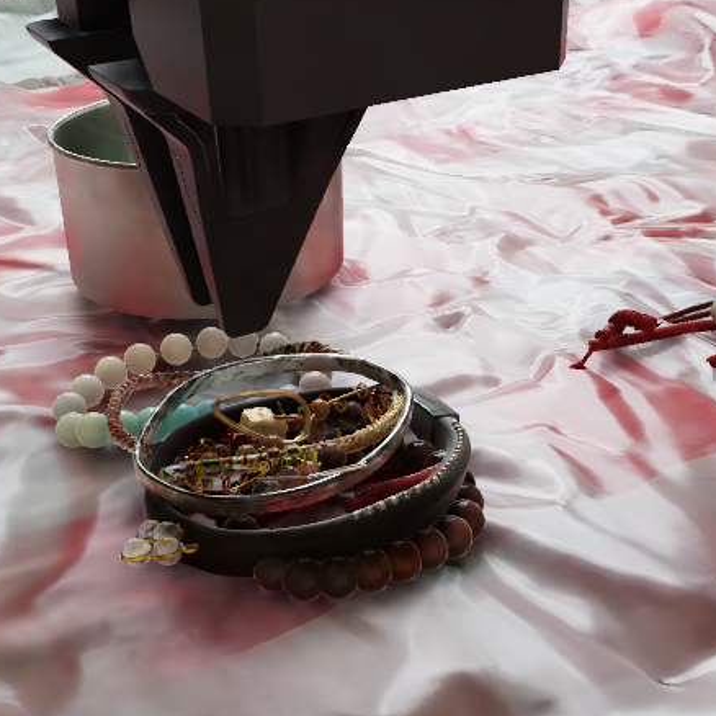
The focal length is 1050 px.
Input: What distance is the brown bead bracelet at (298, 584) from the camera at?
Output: 211 mm
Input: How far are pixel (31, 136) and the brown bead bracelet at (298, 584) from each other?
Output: 399 mm
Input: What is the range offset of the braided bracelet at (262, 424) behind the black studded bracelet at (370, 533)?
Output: 38 mm
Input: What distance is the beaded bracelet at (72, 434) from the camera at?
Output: 264 mm
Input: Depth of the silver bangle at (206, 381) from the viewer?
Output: 267 mm
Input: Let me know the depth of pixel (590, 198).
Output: 428 mm
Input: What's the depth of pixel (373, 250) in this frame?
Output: 393 mm
